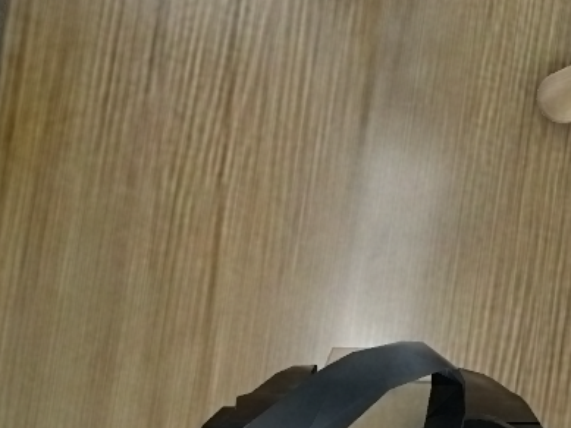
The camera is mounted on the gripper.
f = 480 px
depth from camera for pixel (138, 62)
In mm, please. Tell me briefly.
About 251 mm from the camera.
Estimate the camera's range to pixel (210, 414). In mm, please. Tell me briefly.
Its depth is about 236 mm.
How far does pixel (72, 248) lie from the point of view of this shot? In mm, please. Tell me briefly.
Roughly 254 mm.
